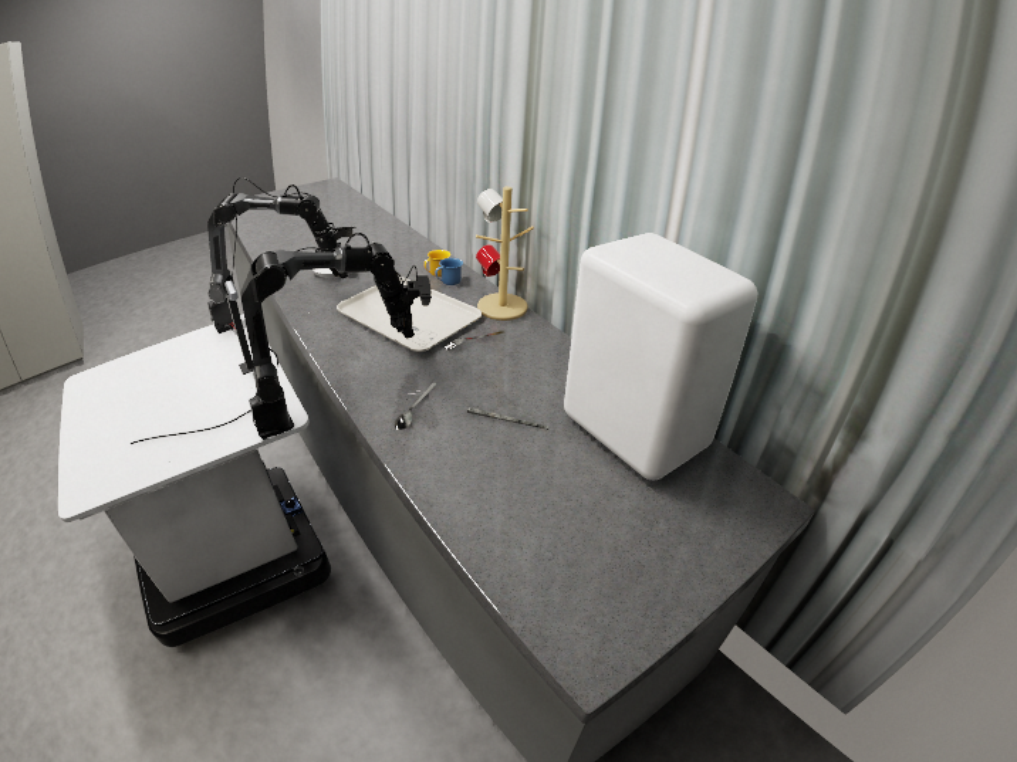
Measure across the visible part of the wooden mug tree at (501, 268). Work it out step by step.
Real size ≈ 38.7 cm
Opposite edges: (498, 320), (508, 186)
Size in pixels = sqrt((508 - 498)^2 + (320 - 186)^2) = 134 px
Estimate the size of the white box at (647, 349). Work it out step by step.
Real size ≈ 44.3 cm
Opposite edges: (616, 454), (679, 245)
Size in pixels = sqrt((679 - 616)^2 + (454 - 245)^2) = 218 px
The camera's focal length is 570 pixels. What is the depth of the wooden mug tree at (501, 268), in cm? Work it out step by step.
Depth = focal length * real size / size in pixels = 570 * 38.7 / 134 = 164.6 cm
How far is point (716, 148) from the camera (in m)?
1.048
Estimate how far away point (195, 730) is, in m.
1.223
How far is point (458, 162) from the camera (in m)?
1.826
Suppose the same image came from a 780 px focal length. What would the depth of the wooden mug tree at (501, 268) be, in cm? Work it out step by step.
Depth = focal length * real size / size in pixels = 780 * 38.7 / 134 = 225.3 cm
